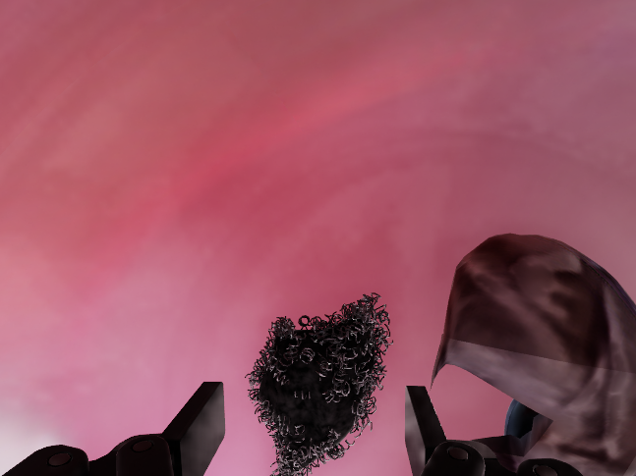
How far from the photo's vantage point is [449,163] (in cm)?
16.4

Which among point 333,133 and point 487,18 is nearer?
point 487,18

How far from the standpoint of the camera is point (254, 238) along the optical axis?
172 millimetres

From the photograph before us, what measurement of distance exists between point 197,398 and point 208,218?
63mm

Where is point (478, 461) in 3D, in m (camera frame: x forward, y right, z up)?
(0.094, 0.038, -0.053)

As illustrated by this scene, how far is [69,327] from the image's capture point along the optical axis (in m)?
0.127

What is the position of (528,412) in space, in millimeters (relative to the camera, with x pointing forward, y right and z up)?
(161, 84, -70)

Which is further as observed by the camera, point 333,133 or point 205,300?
point 205,300

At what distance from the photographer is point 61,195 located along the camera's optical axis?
0.317ft

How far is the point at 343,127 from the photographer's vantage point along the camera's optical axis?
5.71 inches

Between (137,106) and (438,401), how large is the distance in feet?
0.518

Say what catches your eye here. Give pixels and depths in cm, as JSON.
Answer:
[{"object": "brown rag", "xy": [569, 353], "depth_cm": 12.6}]

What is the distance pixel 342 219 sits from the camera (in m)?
0.170

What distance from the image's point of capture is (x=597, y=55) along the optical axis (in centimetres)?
10.9

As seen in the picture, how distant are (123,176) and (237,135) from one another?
34mm

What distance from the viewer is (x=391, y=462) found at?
0.178 metres

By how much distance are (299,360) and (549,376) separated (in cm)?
8.4

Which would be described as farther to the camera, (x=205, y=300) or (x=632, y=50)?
(x=205, y=300)
